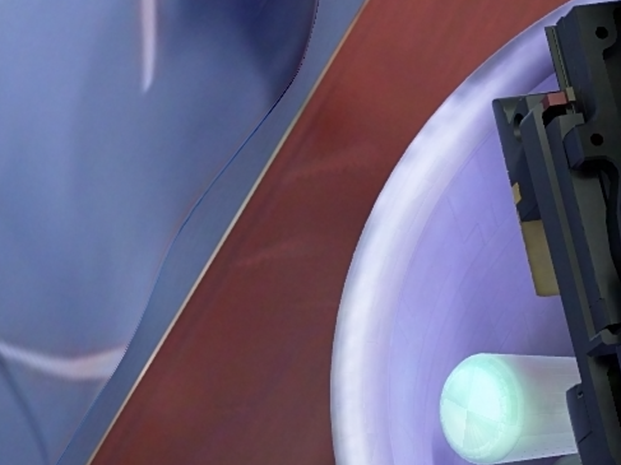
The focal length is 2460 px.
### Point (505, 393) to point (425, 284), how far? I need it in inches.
1.3

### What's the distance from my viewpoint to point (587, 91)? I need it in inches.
17.6

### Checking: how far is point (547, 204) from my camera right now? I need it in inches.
17.9

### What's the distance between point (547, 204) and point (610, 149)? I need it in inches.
0.7

